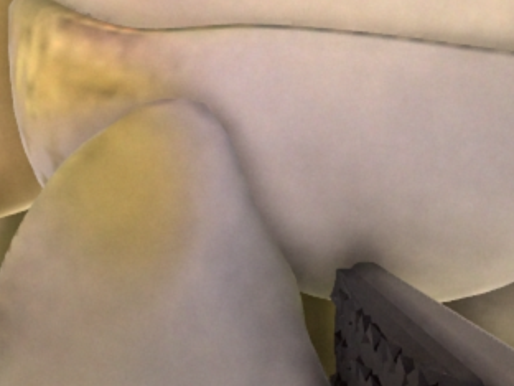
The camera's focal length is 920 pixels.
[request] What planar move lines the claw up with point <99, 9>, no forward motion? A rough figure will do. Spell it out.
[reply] left by zero centimetres and up by five centimetres
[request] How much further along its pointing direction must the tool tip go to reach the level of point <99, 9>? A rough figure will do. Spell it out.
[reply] two centimetres
